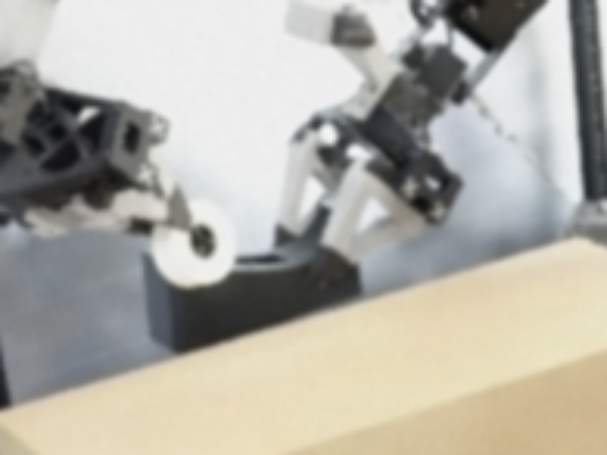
the surface at 396,194 ↔ the white tape roll at 216,247 distance: 17 centimeters
the surface at 449,119 vs the surface at 57,113 closest: the surface at 57,113
farther one between the surface at 365,397 and the surface at 76,272: the surface at 76,272
